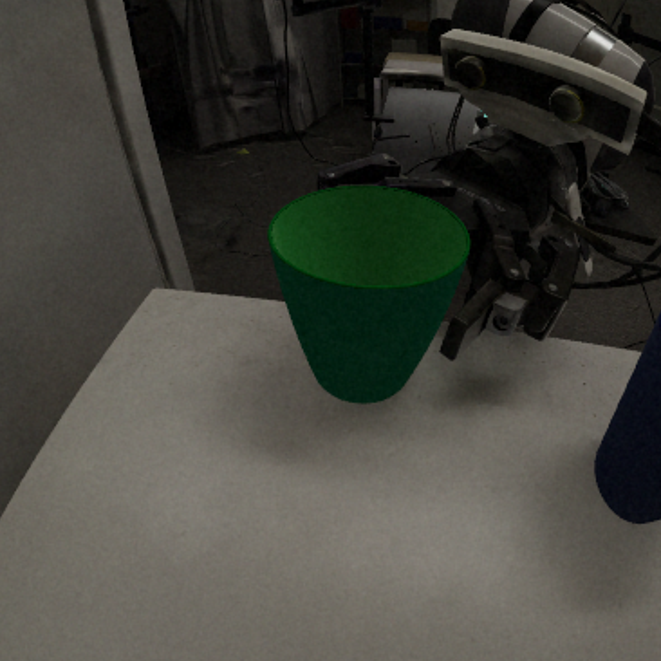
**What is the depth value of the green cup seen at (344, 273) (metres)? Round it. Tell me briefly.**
It's about 0.20 m away.

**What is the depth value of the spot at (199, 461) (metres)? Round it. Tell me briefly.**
It's about 0.16 m away.

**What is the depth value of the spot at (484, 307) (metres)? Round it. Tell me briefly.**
It's about 0.15 m away.

